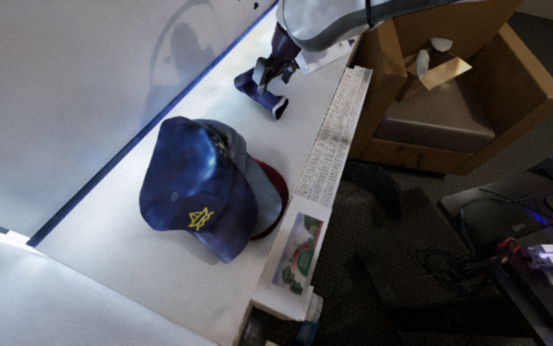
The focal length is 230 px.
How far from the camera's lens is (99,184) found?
19.59 inches

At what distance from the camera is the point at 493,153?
1228 mm

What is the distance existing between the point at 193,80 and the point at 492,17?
1514mm

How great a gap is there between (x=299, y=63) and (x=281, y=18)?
0.085 m

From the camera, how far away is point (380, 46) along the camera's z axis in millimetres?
1063

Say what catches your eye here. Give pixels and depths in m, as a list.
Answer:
- navy cap (200, 175): 0.350 m
- dark bent cylinder (250, 90): 0.643 m

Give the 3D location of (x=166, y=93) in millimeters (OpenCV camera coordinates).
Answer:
(-261, -187, 550)

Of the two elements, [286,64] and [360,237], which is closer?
[286,64]

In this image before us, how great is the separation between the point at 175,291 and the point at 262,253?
6.30 inches

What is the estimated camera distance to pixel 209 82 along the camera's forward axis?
0.703m

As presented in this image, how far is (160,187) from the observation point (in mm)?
371

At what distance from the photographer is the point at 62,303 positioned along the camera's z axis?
0.656ft

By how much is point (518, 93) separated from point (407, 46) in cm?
58.0

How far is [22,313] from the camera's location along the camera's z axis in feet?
0.471

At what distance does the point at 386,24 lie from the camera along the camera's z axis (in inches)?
46.57

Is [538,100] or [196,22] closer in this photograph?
[196,22]

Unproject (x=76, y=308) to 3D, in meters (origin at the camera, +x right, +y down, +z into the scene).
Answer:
(-0.176, 0.119, 0.204)

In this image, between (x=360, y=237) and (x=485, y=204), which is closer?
(x=485, y=204)
